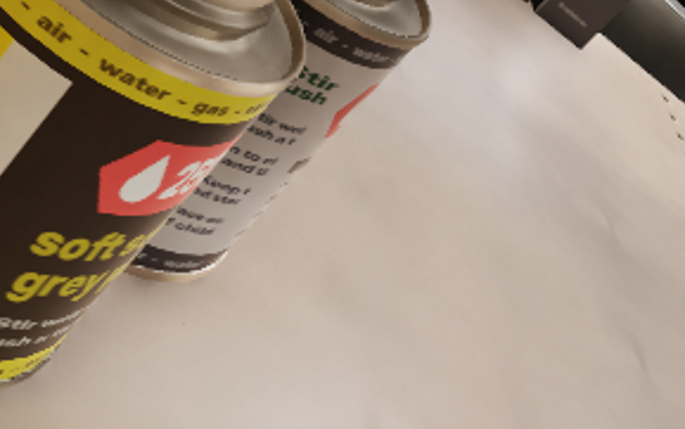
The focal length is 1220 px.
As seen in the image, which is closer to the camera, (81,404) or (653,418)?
(81,404)

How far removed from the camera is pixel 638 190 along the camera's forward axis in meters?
0.579

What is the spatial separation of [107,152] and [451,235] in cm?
22.5

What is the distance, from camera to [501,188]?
1.515 feet

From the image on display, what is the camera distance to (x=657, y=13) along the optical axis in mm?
831

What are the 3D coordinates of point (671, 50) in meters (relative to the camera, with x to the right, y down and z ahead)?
(0.232, -0.115, 0.843)

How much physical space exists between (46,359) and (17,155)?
0.062m

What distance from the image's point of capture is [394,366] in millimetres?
323

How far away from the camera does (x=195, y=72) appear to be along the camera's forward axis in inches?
7.16

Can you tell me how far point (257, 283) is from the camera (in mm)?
307

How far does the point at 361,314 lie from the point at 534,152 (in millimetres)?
208

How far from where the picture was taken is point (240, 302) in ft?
0.974

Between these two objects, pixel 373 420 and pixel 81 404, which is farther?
pixel 373 420

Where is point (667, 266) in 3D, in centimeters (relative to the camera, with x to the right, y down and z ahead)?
(14.3, 2.3, 52.8)

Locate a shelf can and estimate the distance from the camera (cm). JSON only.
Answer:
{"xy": [53, 129], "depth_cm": 18.5}

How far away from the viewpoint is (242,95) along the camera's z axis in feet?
0.627

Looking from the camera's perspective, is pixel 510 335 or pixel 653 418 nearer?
pixel 510 335

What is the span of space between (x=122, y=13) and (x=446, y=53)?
35.9 cm
